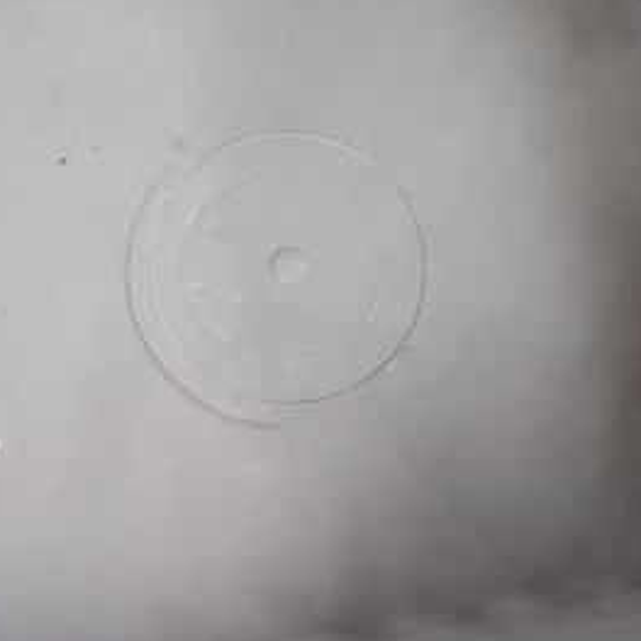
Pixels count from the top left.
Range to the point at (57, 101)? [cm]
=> 22.9 centimetres, roughly.
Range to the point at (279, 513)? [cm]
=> 22.1 centimetres, roughly.
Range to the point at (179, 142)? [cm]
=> 22.9 centimetres, roughly.
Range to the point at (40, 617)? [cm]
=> 21.5 centimetres, roughly.
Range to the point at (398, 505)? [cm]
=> 22.2 centimetres, roughly.
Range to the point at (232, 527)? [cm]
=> 22.0 centimetres, roughly.
